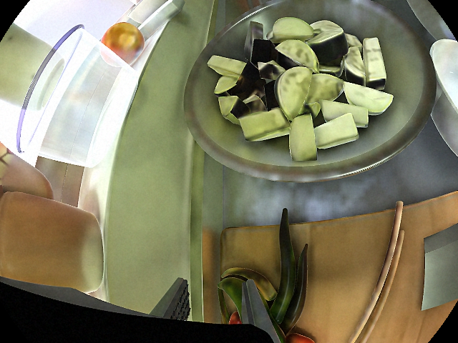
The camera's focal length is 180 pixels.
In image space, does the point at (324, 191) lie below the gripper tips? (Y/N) N.
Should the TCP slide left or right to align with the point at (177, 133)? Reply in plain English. With the gripper as reference, the point at (177, 133) sits to the left.
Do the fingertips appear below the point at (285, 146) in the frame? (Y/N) Y.
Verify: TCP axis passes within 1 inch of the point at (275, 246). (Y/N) N
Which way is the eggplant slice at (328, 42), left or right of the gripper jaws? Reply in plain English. The lateral correction needed for the eggplant slice at (328, 42) is to the right.
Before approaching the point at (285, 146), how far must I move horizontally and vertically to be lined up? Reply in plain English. To line the gripper up with the point at (285, 146), it should move 2.7 inches right and 4.4 inches up.
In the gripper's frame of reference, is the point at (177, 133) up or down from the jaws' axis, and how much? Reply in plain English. The TCP, moving up or down in gripper coordinates to center on the point at (177, 133), needs to go 5.0 inches up.
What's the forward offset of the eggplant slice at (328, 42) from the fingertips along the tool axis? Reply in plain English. In the gripper's forward direction, the gap from the tips to the eggplant slice at (328, 42) measures 0.7 inches.
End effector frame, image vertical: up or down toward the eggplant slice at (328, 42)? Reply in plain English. For the fingers to point right at the eggplant slice at (328, 42), the wrist-cam view says move up.
